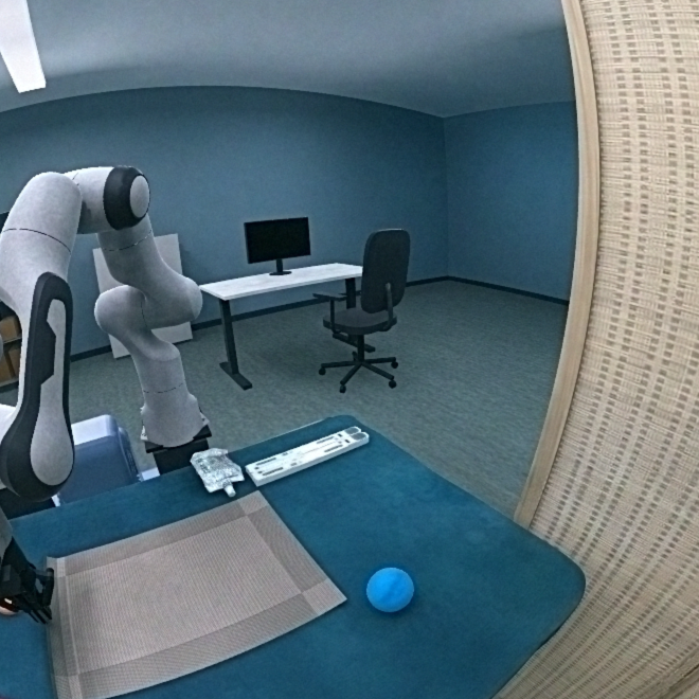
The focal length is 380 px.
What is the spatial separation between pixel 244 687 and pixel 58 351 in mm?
458

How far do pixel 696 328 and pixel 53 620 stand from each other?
0.96m

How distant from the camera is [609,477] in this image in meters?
0.46

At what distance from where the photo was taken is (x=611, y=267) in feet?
1.35

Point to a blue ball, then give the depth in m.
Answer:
(389, 593), 0.416 m

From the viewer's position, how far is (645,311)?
1.264 feet

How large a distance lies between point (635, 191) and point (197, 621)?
809 millimetres

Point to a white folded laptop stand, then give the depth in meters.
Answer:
(334, 448), 0.798 meters

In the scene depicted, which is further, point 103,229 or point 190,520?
point 190,520

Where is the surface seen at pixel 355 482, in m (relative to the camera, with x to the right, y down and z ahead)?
(0.014, 0.260, 0.714)

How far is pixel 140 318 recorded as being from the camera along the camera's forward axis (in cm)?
72.2

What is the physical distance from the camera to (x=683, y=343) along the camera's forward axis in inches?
13.67

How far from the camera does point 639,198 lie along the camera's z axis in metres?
0.35

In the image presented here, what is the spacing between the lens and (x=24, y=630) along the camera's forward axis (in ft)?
1.00

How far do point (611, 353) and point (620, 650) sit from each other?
0.56 m

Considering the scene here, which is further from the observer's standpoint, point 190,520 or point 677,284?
point 190,520

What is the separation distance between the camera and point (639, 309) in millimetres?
392

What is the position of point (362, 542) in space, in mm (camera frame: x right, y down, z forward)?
(27, 314, 565)

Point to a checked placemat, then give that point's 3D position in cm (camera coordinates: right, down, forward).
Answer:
(234, 568), at (-17.3, 34.0, 50.3)

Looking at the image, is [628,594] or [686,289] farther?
[628,594]
